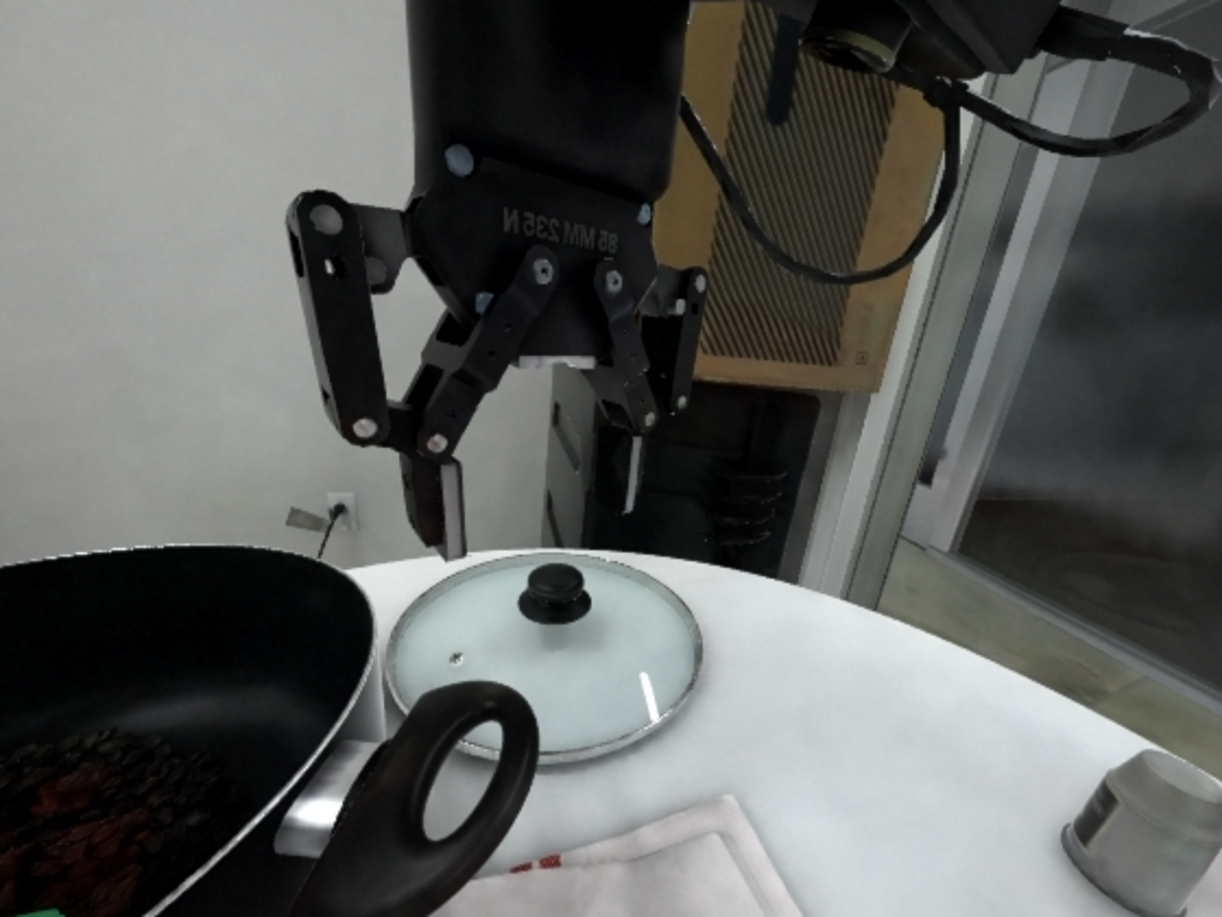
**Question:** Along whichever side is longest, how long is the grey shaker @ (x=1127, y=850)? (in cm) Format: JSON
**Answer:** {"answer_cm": 7.7}

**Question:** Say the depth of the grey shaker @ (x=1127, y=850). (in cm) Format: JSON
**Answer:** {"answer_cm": 21.6}

